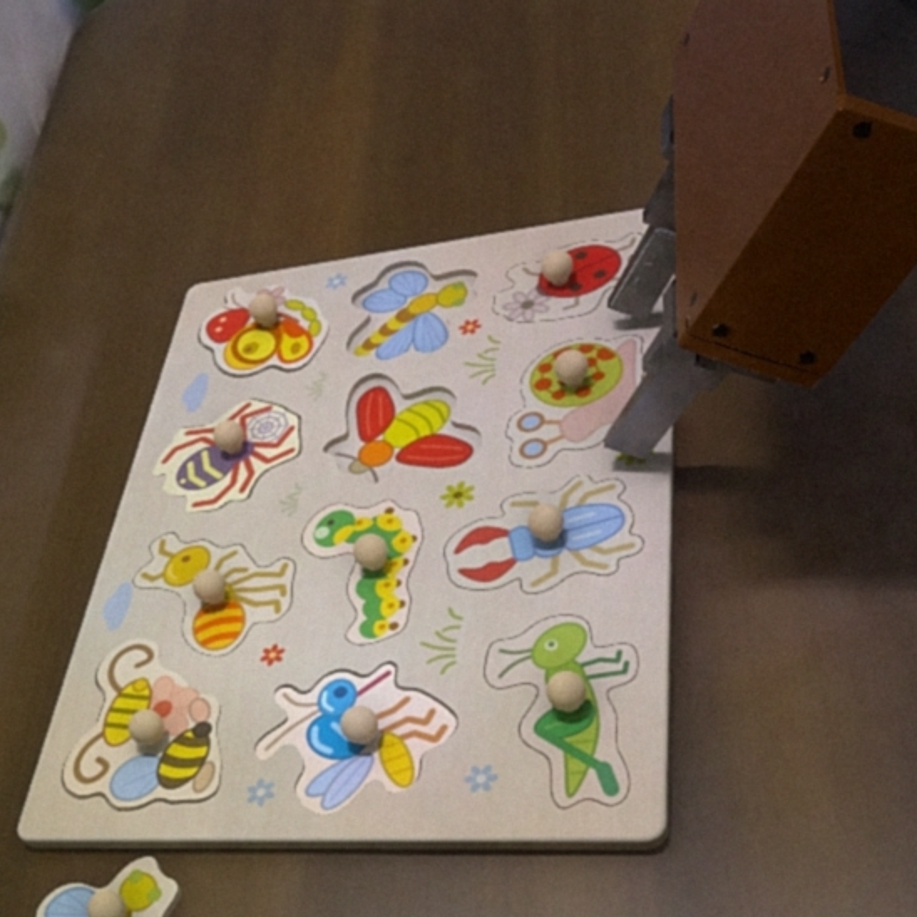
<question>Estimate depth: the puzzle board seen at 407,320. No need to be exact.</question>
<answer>58 cm.</answer>
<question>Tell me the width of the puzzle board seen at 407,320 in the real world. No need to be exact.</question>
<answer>I'd put it at 22 cm.</answer>
